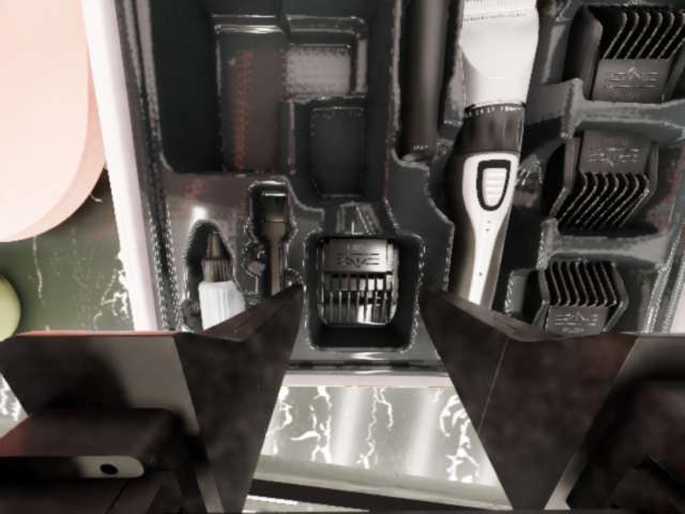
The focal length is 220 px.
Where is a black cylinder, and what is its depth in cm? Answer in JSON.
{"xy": [427, 29], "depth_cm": 9.7}
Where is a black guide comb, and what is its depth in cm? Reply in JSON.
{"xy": [632, 161], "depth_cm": 10.8}
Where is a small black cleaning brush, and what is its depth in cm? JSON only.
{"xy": [276, 228], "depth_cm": 11.3}
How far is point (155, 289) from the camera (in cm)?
10.6
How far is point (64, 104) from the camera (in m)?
0.118
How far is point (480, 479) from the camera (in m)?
0.199
